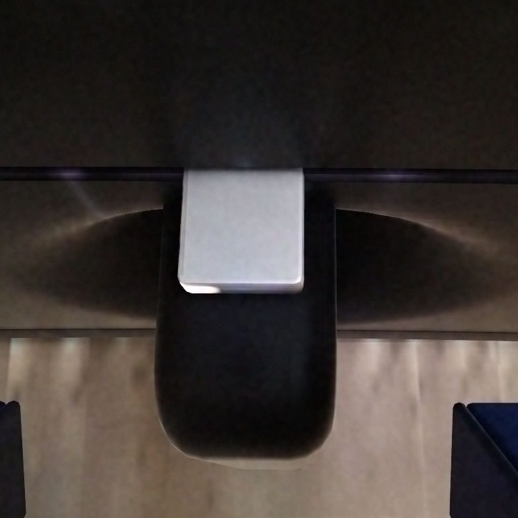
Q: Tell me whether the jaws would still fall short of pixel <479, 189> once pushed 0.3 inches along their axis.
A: Yes.
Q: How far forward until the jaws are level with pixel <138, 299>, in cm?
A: 10.7 centimeters.
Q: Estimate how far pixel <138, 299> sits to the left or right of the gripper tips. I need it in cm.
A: Left: 4.0 centimeters.
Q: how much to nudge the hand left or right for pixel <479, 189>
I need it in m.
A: Right: 0.041 meters.
